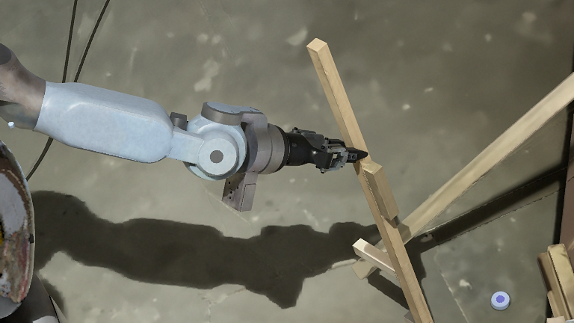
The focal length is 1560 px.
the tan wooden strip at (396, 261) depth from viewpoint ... 8 ft.
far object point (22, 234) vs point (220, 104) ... Point (220, 104).
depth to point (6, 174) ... 5 ft.
